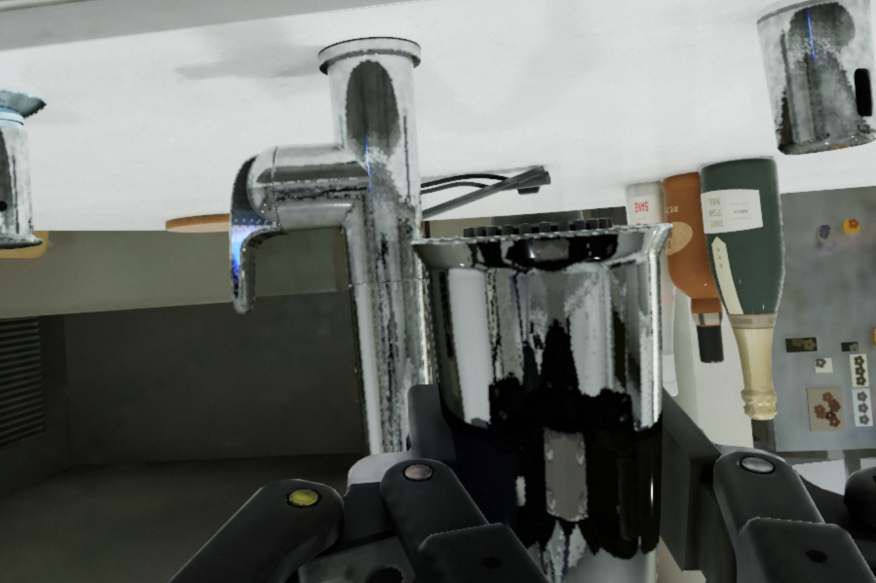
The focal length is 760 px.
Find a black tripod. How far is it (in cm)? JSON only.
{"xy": [531, 178], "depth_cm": 82.8}
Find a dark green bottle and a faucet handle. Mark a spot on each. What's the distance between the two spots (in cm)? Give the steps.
Dark green bottle: at (733, 264), depth ≈ 90.3 cm
Faucet handle: at (247, 211), depth ≈ 36.6 cm
Difference in the image plane ≈ 48.9 cm
Depth difference = 90.3 − 36.6 = 53.7 cm
Distance = √(difference in the image plane² + depth difference²) = √(48.9² + 53.7²) = 72.6 cm
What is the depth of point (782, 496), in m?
0.11
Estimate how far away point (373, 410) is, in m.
0.35
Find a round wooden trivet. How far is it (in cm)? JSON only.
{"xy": [204, 224], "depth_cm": 110.1}
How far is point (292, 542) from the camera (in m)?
0.10
